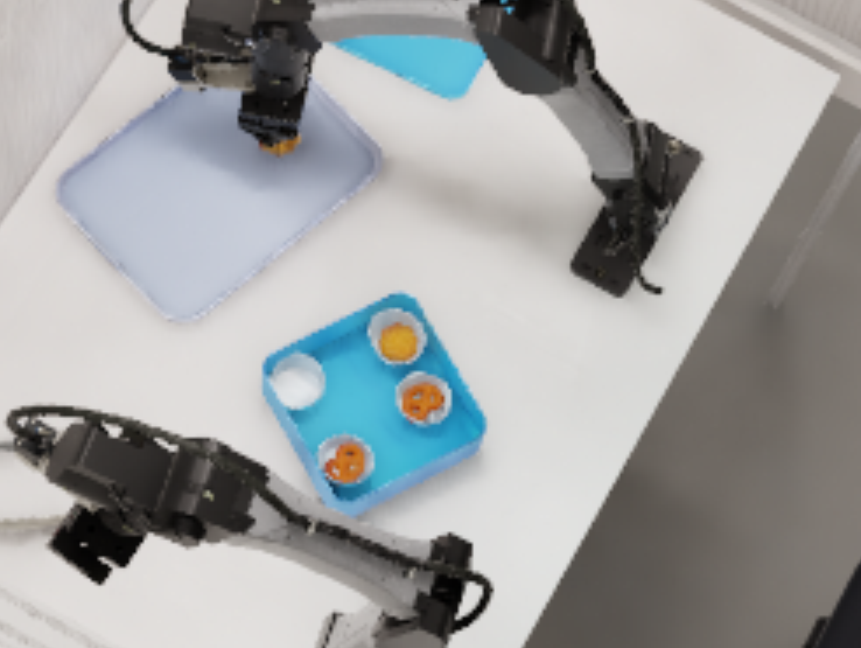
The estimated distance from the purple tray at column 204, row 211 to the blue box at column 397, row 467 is 1 foot.
